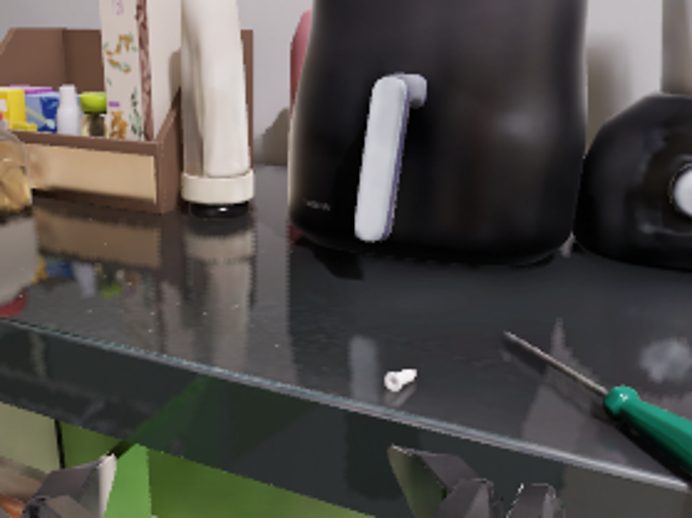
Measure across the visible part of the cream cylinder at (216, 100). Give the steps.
True span ~ 6.8 cm
Edge pixels: (181, 100), (245, 100)
Apparent span = 245 - 181 = 64 px
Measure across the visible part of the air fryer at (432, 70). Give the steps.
True span ~ 23.4 cm
Edge pixels: (305, 56), (587, 87)
Apparent span = sqrt((587 - 305)**2 + (87 - 56)**2) = 284 px
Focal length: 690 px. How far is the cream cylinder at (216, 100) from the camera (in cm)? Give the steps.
Distance = focal length * true span / apparent span = 690 * 6.8 / 64 = 73.3 cm
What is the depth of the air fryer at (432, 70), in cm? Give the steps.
Distance = focal length * true span / apparent span = 690 * 23.4 / 284 = 56.9 cm
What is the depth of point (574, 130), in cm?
56.1
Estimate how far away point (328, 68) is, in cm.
59.1
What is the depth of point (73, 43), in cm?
98.9
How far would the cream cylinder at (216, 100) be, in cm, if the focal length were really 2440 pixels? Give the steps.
Distance = focal length * true span / apparent span = 2440 * 6.8 / 64 = 259.2 cm
